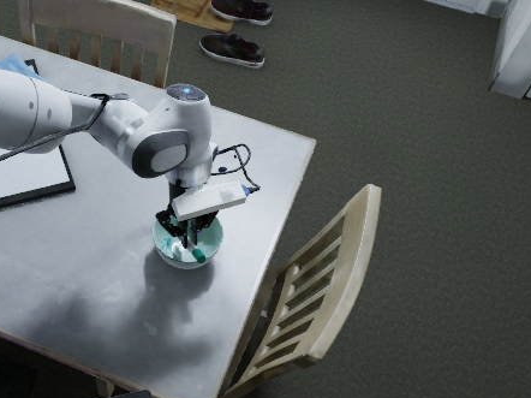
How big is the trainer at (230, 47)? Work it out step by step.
Physical size ≈ 28.4 cm
Opposite edges: (200, 41), (264, 55)
Size in the image = √((264 − 200)² + (55 − 41)²) = 66 px
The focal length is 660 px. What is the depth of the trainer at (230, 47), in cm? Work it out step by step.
Depth = focal length × physical size ÷ size in the image = 660 × 28.4 ÷ 66 = 284.0 cm
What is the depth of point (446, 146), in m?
2.64
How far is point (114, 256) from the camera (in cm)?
142.8
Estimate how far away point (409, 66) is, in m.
2.87
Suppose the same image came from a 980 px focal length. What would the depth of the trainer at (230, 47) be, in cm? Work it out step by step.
Depth = focal length × physical size ÷ size in the image = 980 × 28.4 ÷ 66 = 421.7 cm
